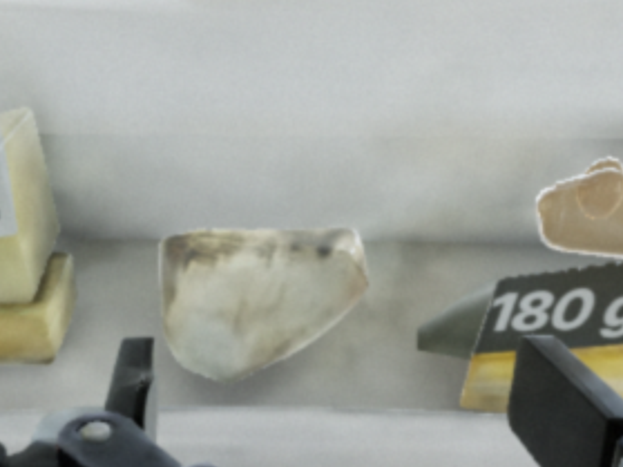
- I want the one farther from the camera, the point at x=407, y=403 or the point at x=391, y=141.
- The point at x=391, y=141
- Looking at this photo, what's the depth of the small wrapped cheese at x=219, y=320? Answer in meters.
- 0.218 m
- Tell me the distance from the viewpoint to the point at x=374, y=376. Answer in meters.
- 0.238 m
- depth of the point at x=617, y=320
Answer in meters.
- 0.226 m
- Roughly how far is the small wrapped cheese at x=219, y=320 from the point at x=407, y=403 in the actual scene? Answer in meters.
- 0.061 m
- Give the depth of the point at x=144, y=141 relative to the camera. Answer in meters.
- 0.281 m
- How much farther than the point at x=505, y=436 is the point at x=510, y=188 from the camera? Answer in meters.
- 0.093 m
